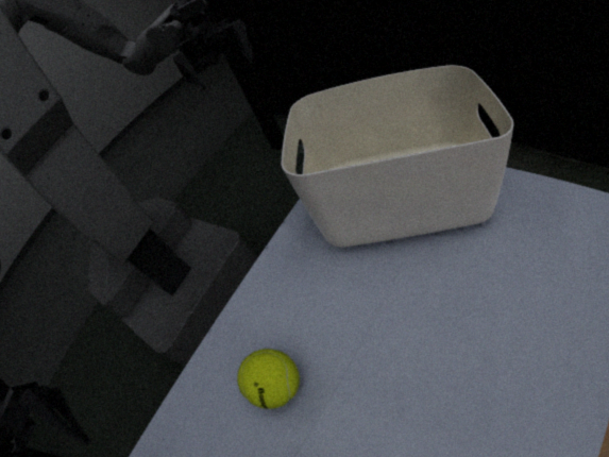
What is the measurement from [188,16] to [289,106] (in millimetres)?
1493

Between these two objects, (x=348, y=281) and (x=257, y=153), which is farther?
(x=257, y=153)

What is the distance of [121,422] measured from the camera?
102.9 centimetres

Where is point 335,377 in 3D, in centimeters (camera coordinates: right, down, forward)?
(3.3, 16.4, 32.7)

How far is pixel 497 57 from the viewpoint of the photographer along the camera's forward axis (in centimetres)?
95.1

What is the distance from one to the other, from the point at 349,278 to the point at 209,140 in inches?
81.31

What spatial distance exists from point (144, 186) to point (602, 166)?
9.009 feet

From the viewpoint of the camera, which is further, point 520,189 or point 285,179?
point 285,179

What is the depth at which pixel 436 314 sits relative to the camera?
331 millimetres

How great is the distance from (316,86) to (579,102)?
127.2cm

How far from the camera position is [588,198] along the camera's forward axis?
33.2cm

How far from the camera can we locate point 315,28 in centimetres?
128.3

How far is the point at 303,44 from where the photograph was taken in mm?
1396

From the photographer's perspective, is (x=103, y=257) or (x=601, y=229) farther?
(x=103, y=257)

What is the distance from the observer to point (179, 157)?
2.216 m

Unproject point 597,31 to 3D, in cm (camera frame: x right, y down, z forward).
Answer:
(93.7, -64.3, 58.2)

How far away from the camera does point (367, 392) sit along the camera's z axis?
30.4 cm
